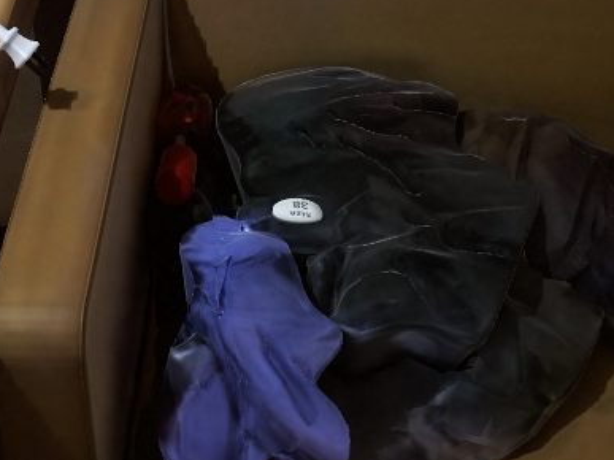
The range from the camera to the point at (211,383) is 947 millimetres.
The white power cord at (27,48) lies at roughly 980 millimetres from the camera.
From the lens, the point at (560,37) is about 1309 millimetres away.
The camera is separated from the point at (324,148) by 1145 millimetres.
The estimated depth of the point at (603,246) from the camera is 1200 millimetres.
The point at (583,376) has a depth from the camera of 1184 millimetres.
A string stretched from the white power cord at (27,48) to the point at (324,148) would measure 296 millimetres.
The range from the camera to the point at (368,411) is 1048 millimetres.
